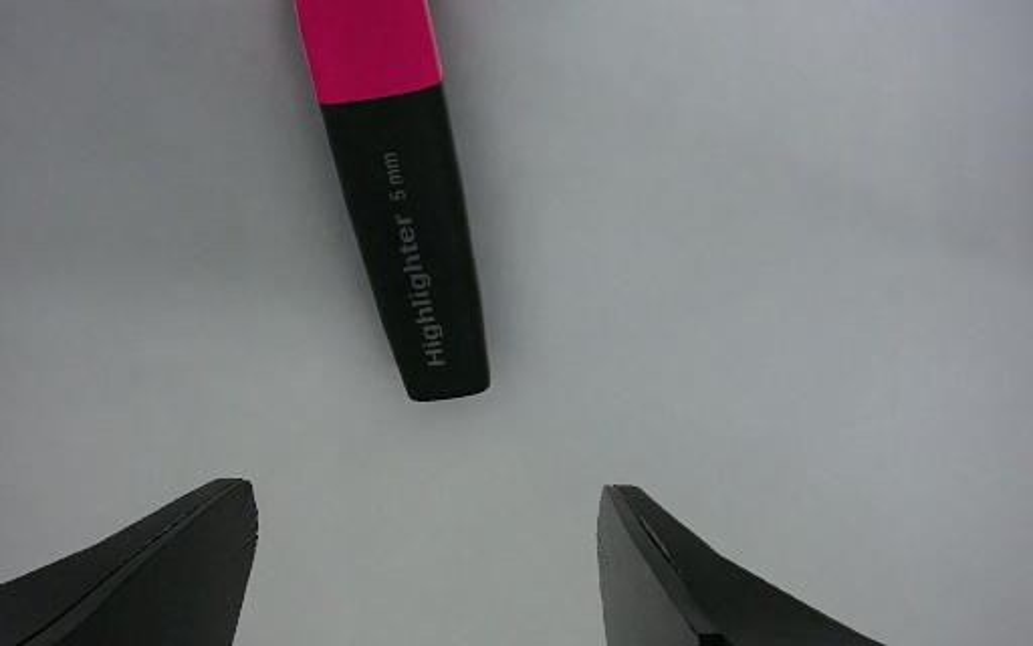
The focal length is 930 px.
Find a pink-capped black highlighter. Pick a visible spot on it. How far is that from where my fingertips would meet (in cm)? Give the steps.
Where the fingertips would meet: pixel (434, 470), depth ~ 14.3 cm
Pink-capped black highlighter: pixel (384, 176), depth ~ 18.6 cm
Forward = object depth - fingertip depth = 18.6 - 14.3 = 4.3 cm
Right of the fingertips ~ -1.4 cm
Down from the fingertips ~ -5.2 cm
Total distance = sqrt(forward**2 + right**2 + down**2) = sqrt(4.3**2 + (-1.4)**2 + (-5.2)**2) = 6.9 cm
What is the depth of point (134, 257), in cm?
21.4
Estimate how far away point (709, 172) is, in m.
0.20
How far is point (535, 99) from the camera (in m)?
0.20
